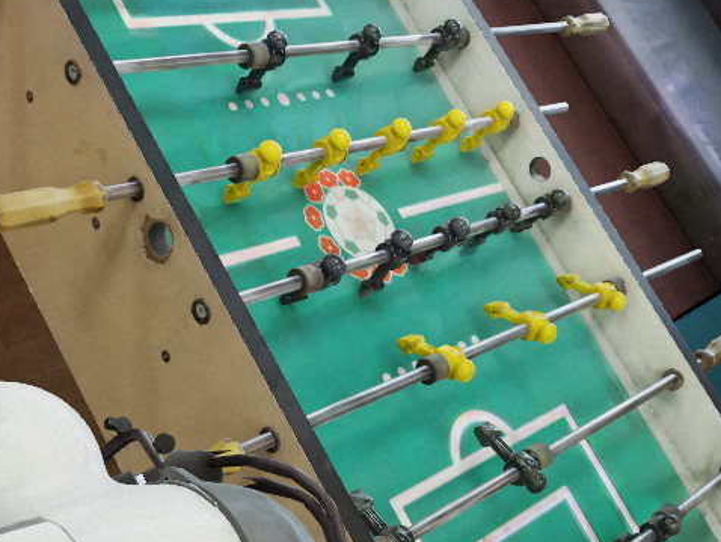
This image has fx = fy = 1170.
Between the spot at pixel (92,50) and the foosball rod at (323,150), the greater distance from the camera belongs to the foosball rod at (323,150).
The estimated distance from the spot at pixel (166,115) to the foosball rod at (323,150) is 19cm.
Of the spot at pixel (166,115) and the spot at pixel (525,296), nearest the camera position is the spot at pixel (166,115).
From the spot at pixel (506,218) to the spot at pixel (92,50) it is 61cm.
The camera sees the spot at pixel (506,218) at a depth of 158cm.
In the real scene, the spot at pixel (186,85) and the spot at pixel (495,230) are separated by 45cm, point to point.
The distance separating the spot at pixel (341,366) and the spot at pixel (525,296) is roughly 39cm.
